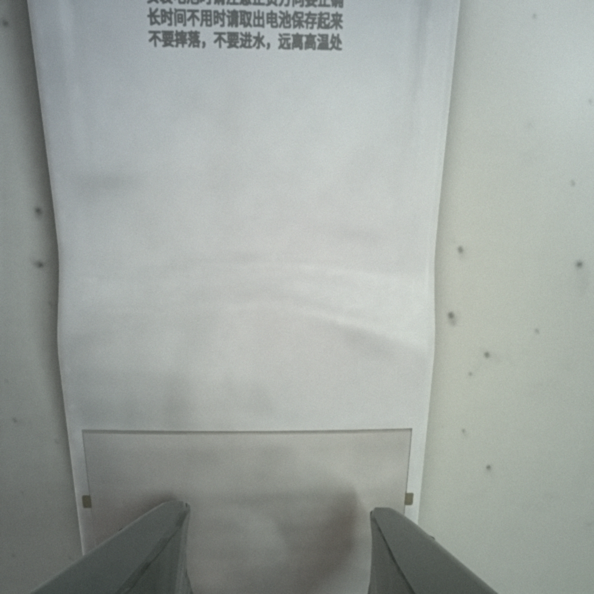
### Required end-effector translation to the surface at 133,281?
left 0.8 in, then up 1.4 in, then forward 0.3 in

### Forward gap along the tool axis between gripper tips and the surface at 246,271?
0.3 in

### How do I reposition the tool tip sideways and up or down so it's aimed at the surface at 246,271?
left 0.2 in, then up 1.5 in

